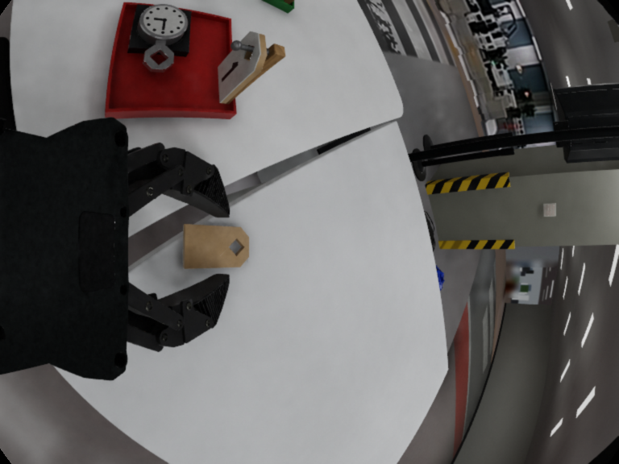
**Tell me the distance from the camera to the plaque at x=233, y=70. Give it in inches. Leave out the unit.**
6.3

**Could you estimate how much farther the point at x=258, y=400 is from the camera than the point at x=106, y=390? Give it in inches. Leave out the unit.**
3.9

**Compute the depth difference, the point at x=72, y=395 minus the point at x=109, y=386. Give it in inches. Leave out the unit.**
14.5

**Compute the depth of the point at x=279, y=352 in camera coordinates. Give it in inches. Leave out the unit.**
10.2

